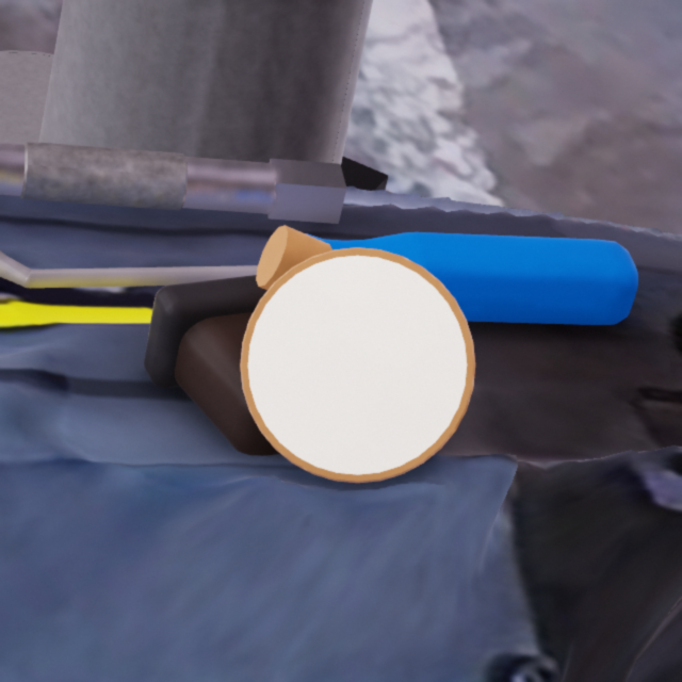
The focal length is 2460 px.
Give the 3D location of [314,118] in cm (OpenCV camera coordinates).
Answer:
(-1.4, -12.0, 133.4)

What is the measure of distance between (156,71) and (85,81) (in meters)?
0.052

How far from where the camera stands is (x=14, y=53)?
5.718ft

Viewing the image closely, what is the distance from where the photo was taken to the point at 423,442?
57.1 cm

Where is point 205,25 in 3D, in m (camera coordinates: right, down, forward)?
(-0.070, -0.163, 1.272)

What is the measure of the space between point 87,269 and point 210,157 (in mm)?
665

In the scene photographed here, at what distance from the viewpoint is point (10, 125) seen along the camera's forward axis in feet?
5.479

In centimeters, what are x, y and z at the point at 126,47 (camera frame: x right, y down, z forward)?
(-11.3, -15.5, 129.6)

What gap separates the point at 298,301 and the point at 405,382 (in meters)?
0.031

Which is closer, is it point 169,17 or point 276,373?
point 276,373

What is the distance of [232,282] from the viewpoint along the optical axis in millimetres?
612

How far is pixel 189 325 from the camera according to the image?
60.4 centimetres

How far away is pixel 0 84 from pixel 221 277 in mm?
1072

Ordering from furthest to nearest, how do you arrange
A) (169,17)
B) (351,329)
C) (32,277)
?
(169,17), (32,277), (351,329)

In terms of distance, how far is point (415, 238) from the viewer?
68.3cm

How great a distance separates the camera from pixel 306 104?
4.337ft

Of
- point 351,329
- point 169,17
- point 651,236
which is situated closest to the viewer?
point 351,329

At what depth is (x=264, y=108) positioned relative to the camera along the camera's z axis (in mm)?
1308

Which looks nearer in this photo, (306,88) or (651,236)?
(651,236)

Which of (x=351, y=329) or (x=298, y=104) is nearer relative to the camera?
(x=351, y=329)

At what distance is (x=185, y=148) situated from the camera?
1.316 meters

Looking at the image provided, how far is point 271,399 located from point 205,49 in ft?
2.392

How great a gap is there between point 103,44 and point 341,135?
0.151 meters
